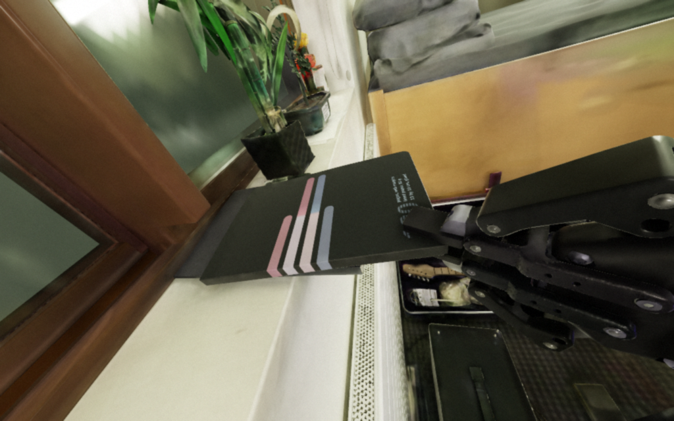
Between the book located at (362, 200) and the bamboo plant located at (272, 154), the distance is 18.4cm.
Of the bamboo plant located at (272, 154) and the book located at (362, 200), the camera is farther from the bamboo plant.
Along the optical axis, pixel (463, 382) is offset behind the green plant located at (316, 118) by 14.8cm.
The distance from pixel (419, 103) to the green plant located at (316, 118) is 68.1cm.
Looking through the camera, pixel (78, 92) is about 14.6cm away.
